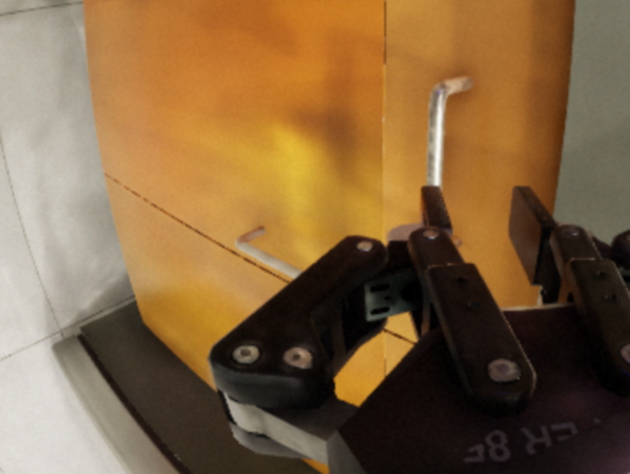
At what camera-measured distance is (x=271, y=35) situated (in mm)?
311

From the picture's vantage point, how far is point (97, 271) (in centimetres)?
87.6

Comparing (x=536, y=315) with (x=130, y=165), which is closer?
(x=536, y=315)

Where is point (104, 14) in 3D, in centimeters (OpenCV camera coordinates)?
(-30.6, -29.0, 53.3)

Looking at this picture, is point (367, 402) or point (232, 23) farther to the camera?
point (232, 23)

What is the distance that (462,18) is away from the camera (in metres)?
0.204

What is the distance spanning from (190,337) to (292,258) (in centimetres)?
36.4

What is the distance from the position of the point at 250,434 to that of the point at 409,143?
208 millimetres

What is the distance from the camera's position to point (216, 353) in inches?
3.36

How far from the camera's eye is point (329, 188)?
1.067ft

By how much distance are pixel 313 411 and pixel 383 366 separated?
295mm

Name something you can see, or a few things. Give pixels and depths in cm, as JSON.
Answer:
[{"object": "door", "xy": [253, 72], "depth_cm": 33.9}]

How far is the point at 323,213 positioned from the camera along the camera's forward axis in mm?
340

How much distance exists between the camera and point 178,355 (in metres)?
0.774

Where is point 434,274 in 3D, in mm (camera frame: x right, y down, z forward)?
(26, 9, 96)

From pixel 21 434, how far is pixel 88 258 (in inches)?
17.43

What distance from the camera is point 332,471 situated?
0.250 ft

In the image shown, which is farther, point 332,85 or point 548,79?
point 332,85
